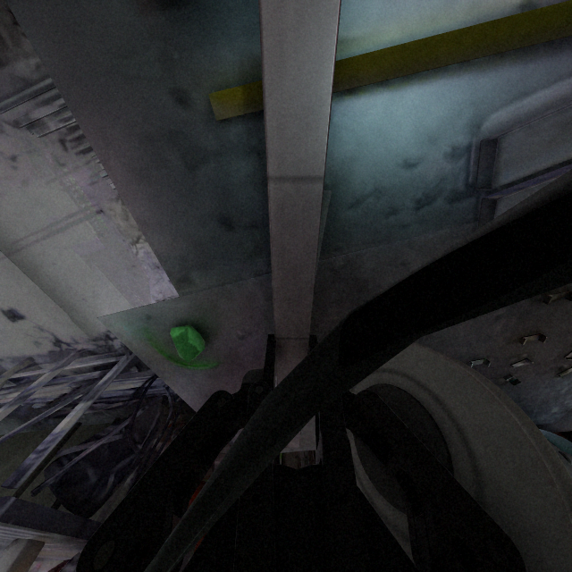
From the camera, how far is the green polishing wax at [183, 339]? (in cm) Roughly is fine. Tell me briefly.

15cm or so.

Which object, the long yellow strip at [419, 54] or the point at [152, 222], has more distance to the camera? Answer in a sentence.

The point at [152, 222] is further.

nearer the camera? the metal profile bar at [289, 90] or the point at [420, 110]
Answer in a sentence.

The metal profile bar at [289, 90] is nearer the lens.

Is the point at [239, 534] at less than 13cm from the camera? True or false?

true

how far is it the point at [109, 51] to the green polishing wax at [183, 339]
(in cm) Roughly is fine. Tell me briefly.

Just about 17cm.

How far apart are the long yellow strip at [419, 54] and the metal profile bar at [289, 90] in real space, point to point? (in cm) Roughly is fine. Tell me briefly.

Roughly 7cm.

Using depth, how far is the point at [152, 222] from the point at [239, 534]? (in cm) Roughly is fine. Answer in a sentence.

It comes to 15cm.

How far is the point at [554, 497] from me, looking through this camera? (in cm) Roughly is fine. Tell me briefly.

7cm or so.

